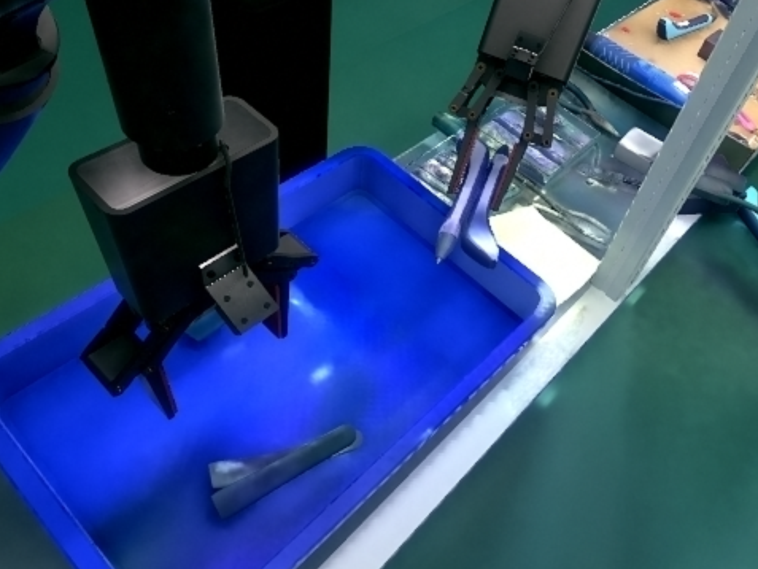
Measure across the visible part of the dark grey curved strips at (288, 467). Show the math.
True size ≈ 12.6 cm
Edges: (216, 508), (354, 430)
Apparent size = √((354 − 216)² + (508 − 430)²) = 159 px
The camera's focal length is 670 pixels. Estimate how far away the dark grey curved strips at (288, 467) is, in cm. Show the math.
Depth = focal length × true size ÷ apparent size = 670 × 12.6 ÷ 159 = 53.1 cm
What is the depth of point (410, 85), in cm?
211.8
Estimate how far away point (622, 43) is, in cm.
112.0
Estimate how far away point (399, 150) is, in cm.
191.8
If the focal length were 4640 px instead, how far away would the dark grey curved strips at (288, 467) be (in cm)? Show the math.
Depth = focal length × true size ÷ apparent size = 4640 × 12.6 ÷ 159 = 367.7 cm
